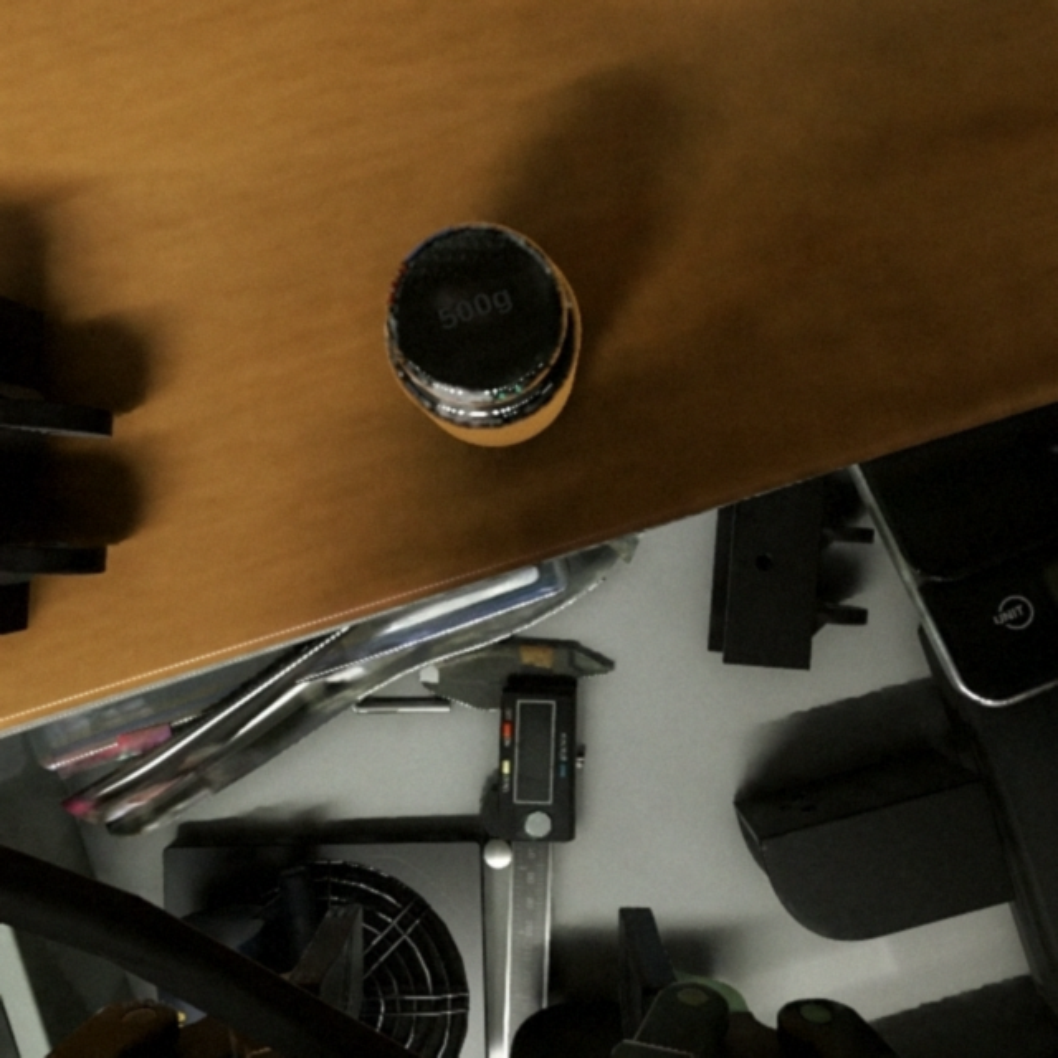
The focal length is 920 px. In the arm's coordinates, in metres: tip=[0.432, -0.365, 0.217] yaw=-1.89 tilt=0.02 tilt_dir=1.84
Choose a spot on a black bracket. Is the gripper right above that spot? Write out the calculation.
Black bracket: at (776, 589)
Where the gripper would land: (514, 758)
Error right in the picture ≈ 0.095 m
Error up in the picture ≈ 0.067 m
Picture right, in the arm's axes = (cos(yaw), sin(yaw)) = (cos(-1.89), sin(-1.89)) = (-0.314, -0.949)
Picture up, in the arm's axes = (-sin(yaw), cos(yaw)) = (0.949, -0.314)
Move = error right * picture right + error up * picture up = 0.095 * (-0.314, -0.949) + 0.067 * (0.949, -0.314) = (0.034, -0.111) m
New position = tip + move = (0.432, -0.365) + (0.034, -0.111) = (0.466, -0.476) m
Distance to move = sqrt(0.034^2 + (-0.111)^2) = 0.116 m
Lined up (within 0.02 m)? 0.116 >= 0.02, so no
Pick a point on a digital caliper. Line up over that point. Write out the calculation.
Digital caliper: at (531, 700)
Where the gripper would land: (514, 758)
Error right in the picture ≈ 0.006 m
Error up in the picture ≈ 0.022 m
Picture right, in the arm's axes = (cos(yaw), sin(yaw)) = (cos(-1.89), sin(-1.89)) = (-0.314, -0.949)
Picture up, in the arm's axes = (-sin(yaw), cos(yaw)) = (0.949, -0.314)
Move = error right * picture right + error up * picture up = 0.006 * (-0.314, -0.949) + 0.022 * (0.949, -0.314) = (0.019, -0.013) m
New position = tip + move = (0.432, -0.365) + (0.019, -0.013) = (0.451, -0.378) m
Distance to move = sqrt(0.019^2 + (-0.013)^2) = 0.023 m
Lined up before moving (within 0.02 m)? 0.023 >= 0.02, so no
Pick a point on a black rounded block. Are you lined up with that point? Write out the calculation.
Black rounded block: at (850, 858)
Where the gripper would land: (514, 758)
Error right in the picture ≈ 0.119 m
Error up in the picture ≈ -0.027 m
Picture right, in the arm's axes = (cos(yaw), sin(yaw)) = (cos(-1.89), sin(-1.89)) = (-0.314, -0.949)
Picture up, in the arm's axes = (-sin(yaw), cos(yaw)) = (0.949, -0.314)
Move = error right * picture right + error up * picture up = 0.119 * (-0.314, -0.949) + (-0.027) * (0.949, -0.314) = (-0.063, -0.104) m
New position = tip + move = (0.432, -0.365) + (-0.063, -0.104) = (0.369, -0.469) m
Distance to move = sqrt((-0.063)^2 + (-0.104)^2) = 0.122 m
Lined up (within 0.02 m)? 0.122 >= 0.02, so no
